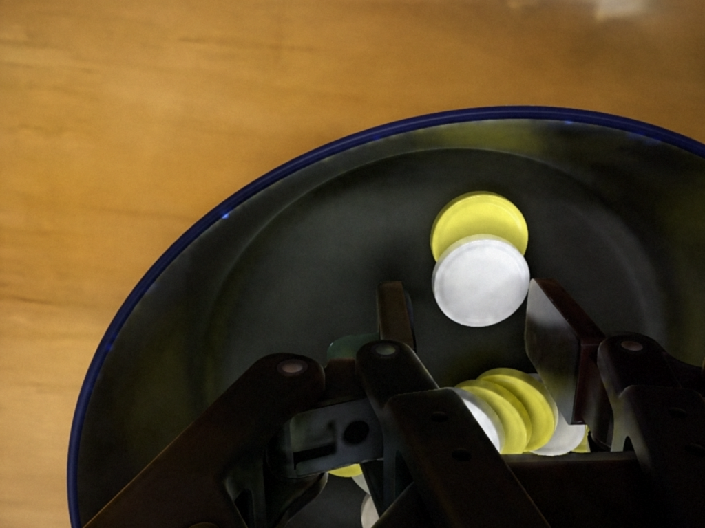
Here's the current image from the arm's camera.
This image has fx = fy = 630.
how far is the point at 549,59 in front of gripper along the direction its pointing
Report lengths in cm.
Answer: Roughly 1.7 centimetres ahead of the tips.
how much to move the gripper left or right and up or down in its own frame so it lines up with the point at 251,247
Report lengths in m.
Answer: Go 0.057 metres left and 0.016 metres up.
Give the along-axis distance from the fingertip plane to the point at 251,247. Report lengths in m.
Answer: 0.006 metres more.
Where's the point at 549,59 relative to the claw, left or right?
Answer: Confirmed: right.
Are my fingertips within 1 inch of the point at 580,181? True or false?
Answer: False.
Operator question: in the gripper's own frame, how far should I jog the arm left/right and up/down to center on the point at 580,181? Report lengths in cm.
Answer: Shift 2.9 centimetres right and 3.4 centimetres up.
